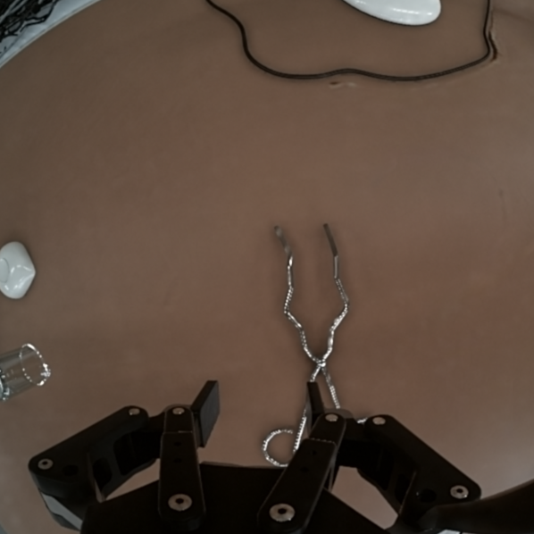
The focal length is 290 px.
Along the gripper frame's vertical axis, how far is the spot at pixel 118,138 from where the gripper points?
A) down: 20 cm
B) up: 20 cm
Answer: B
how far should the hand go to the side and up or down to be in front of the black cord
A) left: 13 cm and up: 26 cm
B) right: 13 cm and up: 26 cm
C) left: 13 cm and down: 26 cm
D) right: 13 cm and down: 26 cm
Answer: B
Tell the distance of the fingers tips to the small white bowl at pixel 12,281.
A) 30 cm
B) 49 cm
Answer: A
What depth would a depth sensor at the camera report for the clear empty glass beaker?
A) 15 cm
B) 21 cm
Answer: B
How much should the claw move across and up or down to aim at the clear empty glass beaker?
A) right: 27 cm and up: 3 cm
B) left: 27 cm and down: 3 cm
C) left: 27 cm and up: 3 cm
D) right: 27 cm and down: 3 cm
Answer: B
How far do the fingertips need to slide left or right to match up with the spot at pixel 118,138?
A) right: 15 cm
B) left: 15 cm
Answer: B
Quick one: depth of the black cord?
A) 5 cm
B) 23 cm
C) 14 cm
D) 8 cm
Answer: B
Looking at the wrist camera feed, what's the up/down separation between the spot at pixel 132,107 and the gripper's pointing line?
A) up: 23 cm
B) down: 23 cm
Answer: A
